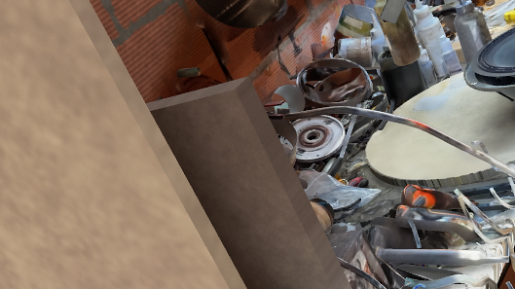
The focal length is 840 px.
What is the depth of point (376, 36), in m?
1.505
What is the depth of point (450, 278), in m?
0.908
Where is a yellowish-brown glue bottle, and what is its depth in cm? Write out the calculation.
Location: (397, 40)
Endpoints: (384, 37), (411, 27)
Span in the image = sqrt((411 - 384)^2 + (37 - 27)^2) = 29 px
Actual span ≈ 4.4 cm
Depth = focal length * actual span / span in the image = 840 * 4.4 / 29 = 127.4 cm
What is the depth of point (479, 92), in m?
1.306
